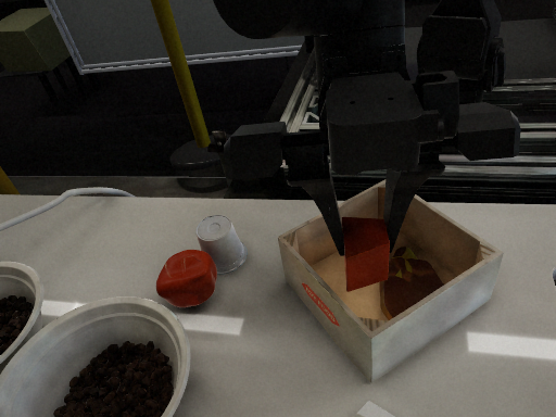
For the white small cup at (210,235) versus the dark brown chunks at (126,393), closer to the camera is the dark brown chunks.
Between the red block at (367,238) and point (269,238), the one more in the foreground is the red block at (367,238).
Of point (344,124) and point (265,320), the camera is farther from point (265,320).
